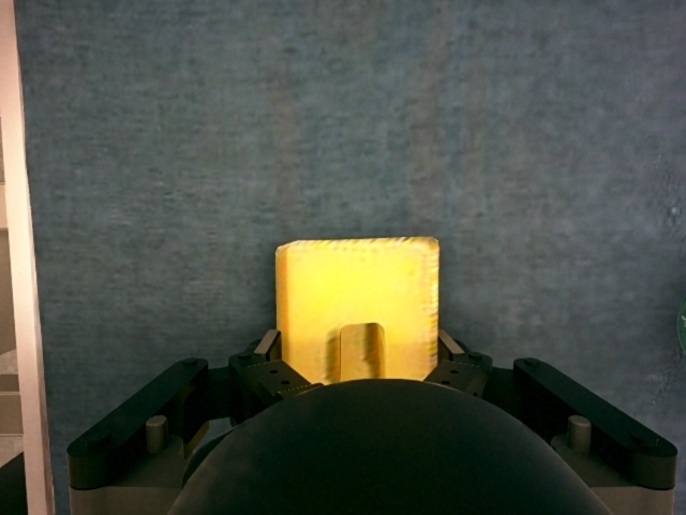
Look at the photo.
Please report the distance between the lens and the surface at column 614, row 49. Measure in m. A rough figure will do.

0.19 metres.

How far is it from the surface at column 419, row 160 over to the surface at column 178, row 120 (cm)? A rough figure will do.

12 centimetres.

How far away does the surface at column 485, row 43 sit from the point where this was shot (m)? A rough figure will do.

0.19 metres.

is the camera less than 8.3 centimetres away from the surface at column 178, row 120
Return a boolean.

False

